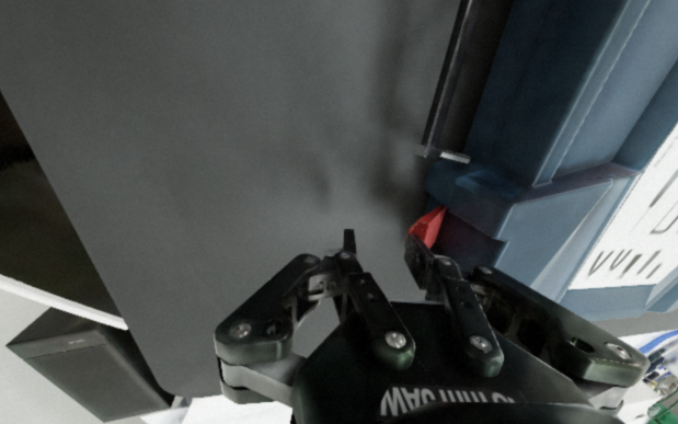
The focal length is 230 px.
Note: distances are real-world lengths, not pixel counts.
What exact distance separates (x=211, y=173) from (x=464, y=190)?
0.186 meters

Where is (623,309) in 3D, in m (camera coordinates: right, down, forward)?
(0.246, 0.084, 0.196)

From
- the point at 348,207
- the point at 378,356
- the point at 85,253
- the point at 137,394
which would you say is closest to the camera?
the point at 378,356

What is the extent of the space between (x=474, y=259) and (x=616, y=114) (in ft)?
0.354

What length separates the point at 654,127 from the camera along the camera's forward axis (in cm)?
12.3

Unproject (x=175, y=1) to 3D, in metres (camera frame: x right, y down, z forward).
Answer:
(-0.094, -0.121, 0.131)

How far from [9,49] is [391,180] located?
0.253 metres

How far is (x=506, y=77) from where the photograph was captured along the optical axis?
0.146 meters

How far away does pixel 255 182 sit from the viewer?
7.32 inches

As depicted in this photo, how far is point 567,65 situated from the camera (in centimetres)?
11.4

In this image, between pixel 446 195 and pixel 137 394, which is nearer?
pixel 446 195

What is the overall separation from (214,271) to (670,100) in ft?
1.079

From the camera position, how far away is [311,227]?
0.702 feet

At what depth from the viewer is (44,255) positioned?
18.82 inches

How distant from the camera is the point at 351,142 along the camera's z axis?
0.184 metres

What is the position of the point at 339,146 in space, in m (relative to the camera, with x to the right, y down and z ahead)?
(0.000, -0.053, 0.183)

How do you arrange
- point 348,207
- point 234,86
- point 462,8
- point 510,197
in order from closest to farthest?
point 462,8
point 510,197
point 234,86
point 348,207

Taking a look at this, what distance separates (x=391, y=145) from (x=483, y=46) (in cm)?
9.3

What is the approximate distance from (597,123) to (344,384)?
179mm

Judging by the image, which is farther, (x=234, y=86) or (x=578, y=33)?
(x=234, y=86)

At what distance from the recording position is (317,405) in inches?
2.18

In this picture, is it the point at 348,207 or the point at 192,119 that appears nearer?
the point at 192,119

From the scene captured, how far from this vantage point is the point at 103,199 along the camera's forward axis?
0.569 ft
